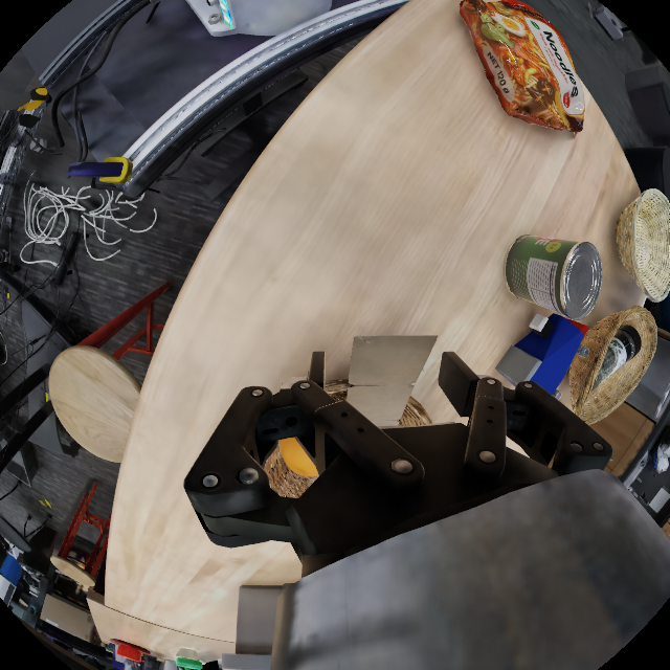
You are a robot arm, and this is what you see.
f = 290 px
Need the closer of the pale yellow basket at [630, 249] and the stool at [94, 421] to the camera.
=> The pale yellow basket, it seems.
The brown paper at [393, 365] and point [387, 164]: which one is nearer to the camera?
=> That would be the brown paper at [393, 365].
Is the can at [535, 271] at less than 50 cm from the camera? Return a boolean.
=> true
Is point [103, 240] less than 230 cm from the camera? Return a boolean.
=> true
What is the depth value of point [325, 236]?
=> It's roughly 21 cm from the lens.
Point [215, 350] or point [506, 384], which one's closer?
=> Point [215, 350], by the look of it.
Where along the depth axis is point [395, 21], counting from the camera?
=> Approximately 15 cm.
please estimate depth for point [101, 380]
=> It's roughly 51 cm from the lens.
